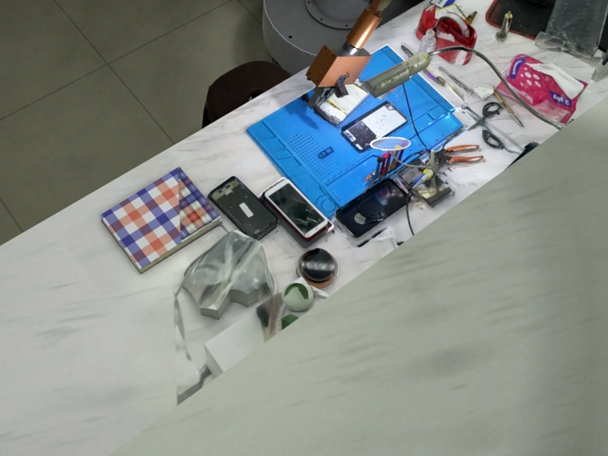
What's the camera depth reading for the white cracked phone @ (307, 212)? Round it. Around 159 cm.
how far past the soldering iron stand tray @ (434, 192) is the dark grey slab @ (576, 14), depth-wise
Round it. Around 28 cm.
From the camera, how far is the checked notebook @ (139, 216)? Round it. Around 156 cm.
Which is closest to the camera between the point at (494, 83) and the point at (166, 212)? The point at (166, 212).
